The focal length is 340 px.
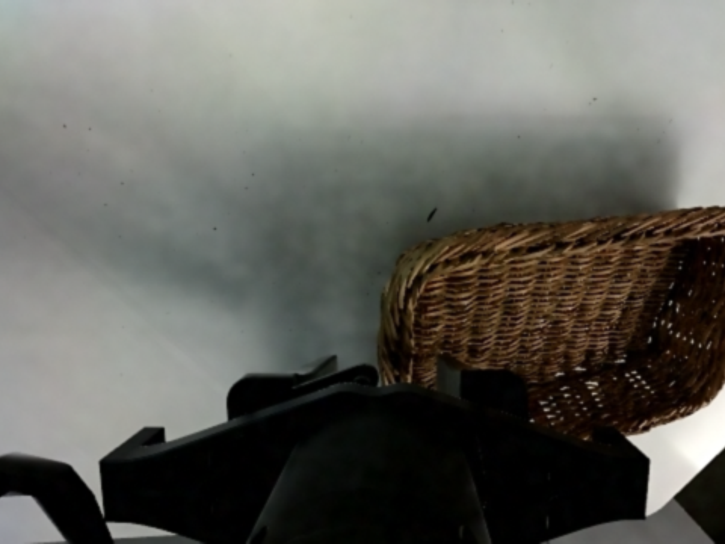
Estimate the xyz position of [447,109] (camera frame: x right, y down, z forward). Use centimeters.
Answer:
(4.9, -9.2, 19.0)

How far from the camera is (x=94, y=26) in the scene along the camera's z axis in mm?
156

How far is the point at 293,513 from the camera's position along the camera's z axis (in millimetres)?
66

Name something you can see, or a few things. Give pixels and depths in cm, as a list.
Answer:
- brown wicker basket [692, 375]: 26.9 cm

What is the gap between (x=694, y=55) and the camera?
0.194 m

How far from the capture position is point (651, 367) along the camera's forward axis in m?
0.291

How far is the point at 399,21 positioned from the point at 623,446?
20.1cm

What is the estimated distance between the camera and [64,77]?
163 mm

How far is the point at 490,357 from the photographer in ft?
0.868

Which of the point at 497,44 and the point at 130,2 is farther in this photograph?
the point at 497,44

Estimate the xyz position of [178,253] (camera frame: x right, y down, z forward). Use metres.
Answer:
(-0.101, -0.010, 0.205)

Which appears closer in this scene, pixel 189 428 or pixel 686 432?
pixel 189 428

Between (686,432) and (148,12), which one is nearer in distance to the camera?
(148,12)

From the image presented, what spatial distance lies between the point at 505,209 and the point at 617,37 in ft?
0.374

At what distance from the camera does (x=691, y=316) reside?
0.263 meters

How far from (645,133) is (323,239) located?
229 millimetres

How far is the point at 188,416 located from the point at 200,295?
0.102m

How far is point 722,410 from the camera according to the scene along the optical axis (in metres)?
0.415
